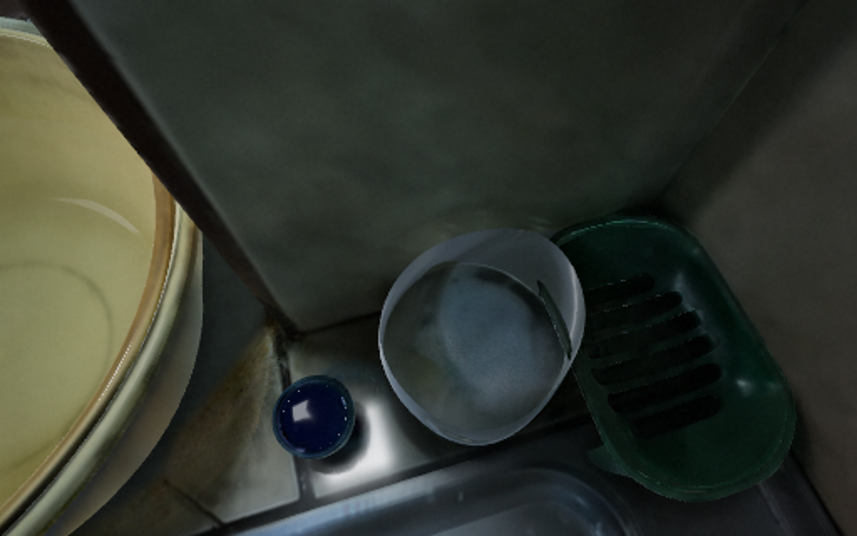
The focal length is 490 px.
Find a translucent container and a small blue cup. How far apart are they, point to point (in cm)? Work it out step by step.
Translucent container: pixel (502, 365), depth: about 26.5 cm
Small blue cup: pixel (322, 427), depth: about 25.5 cm
Offset across the image: about 10.0 cm
Depth offset = 26.5 - 25.5 = 1.0 cm
Straight-line distance = sqrt(offset across the image^2 + depth offset^2) = sqrt(10.0^2 + 1.0^2) = 10.0 cm
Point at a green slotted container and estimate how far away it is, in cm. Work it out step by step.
Pixel: (668, 471)
Edge pixels: (653, 216), (703, 502)
Apparent size = sqrt((703 - 653)^2 + (502 - 216)^2) = 290 px
True size: about 15.4 cm
Depth = focal length * true size / apparent size = 490 * 15.4 / 290 = 26.0 cm
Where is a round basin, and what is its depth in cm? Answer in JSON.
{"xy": [141, 391], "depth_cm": 18.4}
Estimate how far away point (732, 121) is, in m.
0.238
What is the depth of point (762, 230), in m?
0.238
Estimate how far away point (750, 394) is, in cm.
25.9
